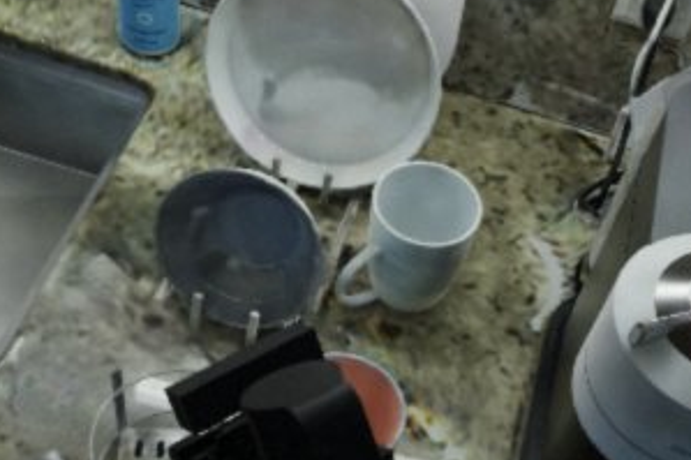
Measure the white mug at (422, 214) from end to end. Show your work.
Actual size ≈ 13.5 cm
Opposite edges: (386, 305), (443, 164)
Size in the image = √((443 − 386)² + (305 − 164)²) = 152 px
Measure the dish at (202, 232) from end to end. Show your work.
Actual size ≈ 14.0 cm
Opposite edges: (155, 248), (322, 248)
Size in the image = 322 − 155 = 167 px
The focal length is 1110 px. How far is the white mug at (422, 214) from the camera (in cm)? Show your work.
Distance = focal length × actual size / size in the image = 1110 × 13.5 / 152 = 98.6 cm
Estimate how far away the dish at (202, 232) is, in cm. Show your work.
Distance = focal length × actual size / size in the image = 1110 × 14.0 / 167 = 93.1 cm
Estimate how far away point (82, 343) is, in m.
0.931
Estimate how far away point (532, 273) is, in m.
1.052
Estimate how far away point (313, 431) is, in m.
0.561
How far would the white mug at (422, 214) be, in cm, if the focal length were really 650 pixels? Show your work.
Distance = focal length × actual size / size in the image = 650 × 13.5 / 152 = 57.7 cm
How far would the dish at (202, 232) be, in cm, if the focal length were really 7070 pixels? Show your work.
Distance = focal length × actual size / size in the image = 7070 × 14.0 / 167 = 592.7 cm
